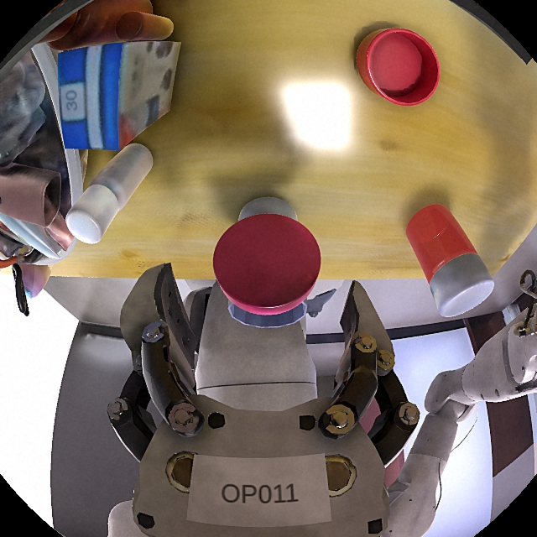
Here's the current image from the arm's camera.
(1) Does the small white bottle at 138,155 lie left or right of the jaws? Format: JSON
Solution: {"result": "left"}
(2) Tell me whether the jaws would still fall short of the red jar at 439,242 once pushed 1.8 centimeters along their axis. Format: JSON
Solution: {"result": true}
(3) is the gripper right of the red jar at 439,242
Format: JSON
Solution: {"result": false}
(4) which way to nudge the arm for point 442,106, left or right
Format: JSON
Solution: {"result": "right"}
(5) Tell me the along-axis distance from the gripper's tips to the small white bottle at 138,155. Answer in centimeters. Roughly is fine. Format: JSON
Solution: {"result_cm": 6}
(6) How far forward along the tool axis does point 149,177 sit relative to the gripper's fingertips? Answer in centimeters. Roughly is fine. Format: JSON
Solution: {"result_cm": 8}
